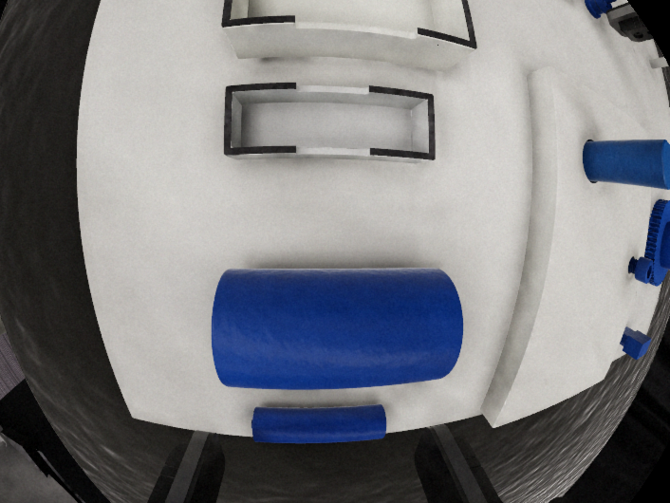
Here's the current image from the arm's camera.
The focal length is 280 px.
[request] 4.3 cm forward along the gripper axis — would that still leave it short of the spot at pixel (511, 27)? Return a boolean.
[reply] False
[request] pointing at the spot at pixel (390, 467): required horizontal and vertical move
Give it in centimeters.
[reply] 4.1 cm right and 5.8 cm down, roughly.
[request] What direction, left or right, puts the gripper in line with the spot at pixel (508, 148)?
[reply] Easy: right.
[request] What advance is still needed to bring the fingertips level with the thin blue cylinder near (319, 426) (centimeters)?
[reply] Approx. 0.8 cm.
[request] How far ahead, along the approach direction, is the spot at pixel (508, 148) from the gripper fingers (centimeters)?
[reply] Estimated 2.0 cm.
